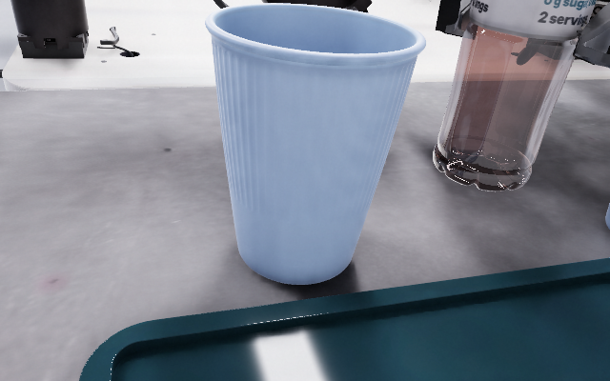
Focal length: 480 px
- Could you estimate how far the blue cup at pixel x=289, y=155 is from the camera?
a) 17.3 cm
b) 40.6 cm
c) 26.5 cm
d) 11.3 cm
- a
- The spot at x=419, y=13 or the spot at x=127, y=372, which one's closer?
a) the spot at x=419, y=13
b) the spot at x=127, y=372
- b
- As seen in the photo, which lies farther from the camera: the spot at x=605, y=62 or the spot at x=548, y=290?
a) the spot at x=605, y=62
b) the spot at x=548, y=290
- a
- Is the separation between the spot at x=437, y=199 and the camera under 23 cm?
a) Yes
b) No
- b
